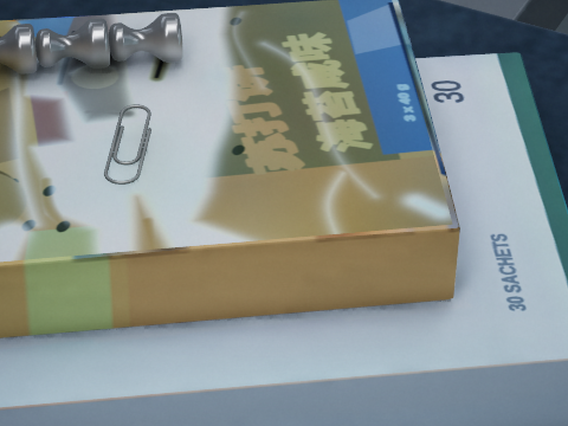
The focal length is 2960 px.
[request] Work out how far the surface at 155,89 is from the camera's viewpoint. Use a full sentence.
[reply] Looking through the camera, the surface at 155,89 is about 64.6 cm away.
[request] Camera distance of the surface at 420,109? Use a full sentence.
[reply] The estimated depth of the surface at 420,109 from the camera is 63.9 cm.
[request] I'd like the distance from the camera to the surface at 501,134. Use a full sentence.
[reply] From the viewpoint of this photo, the surface at 501,134 is 66.6 cm away.
[request] What depth does the camera see the surface at 342,92 at? Use a full sentence.
[reply] The surface at 342,92 sits 64.4 cm from the camera.
